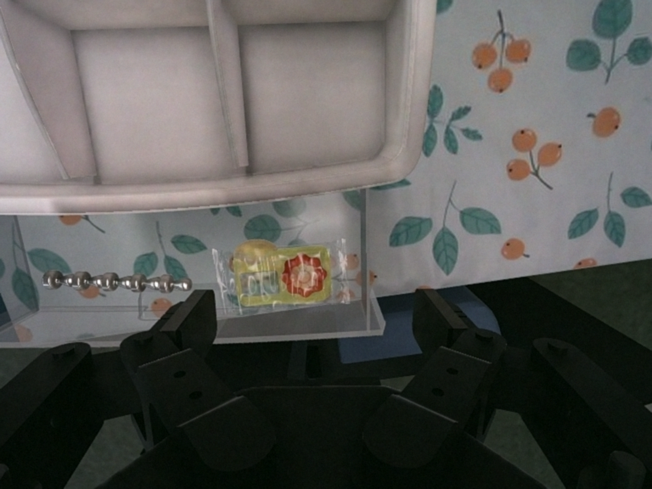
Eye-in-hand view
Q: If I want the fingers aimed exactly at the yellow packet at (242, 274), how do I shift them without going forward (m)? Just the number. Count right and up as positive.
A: [-0.039, +0.002]
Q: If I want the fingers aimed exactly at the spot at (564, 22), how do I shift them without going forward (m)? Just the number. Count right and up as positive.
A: [+0.213, +0.170]
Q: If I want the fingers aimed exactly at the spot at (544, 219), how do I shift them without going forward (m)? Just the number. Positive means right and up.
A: [+0.221, +0.002]
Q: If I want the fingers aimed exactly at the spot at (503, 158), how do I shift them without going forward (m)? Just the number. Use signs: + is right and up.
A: [+0.174, +0.059]
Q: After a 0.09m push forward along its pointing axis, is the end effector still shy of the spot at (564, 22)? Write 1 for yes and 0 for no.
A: 1
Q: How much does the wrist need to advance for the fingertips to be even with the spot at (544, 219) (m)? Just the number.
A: 0.183
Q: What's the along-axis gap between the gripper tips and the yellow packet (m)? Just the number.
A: 0.036
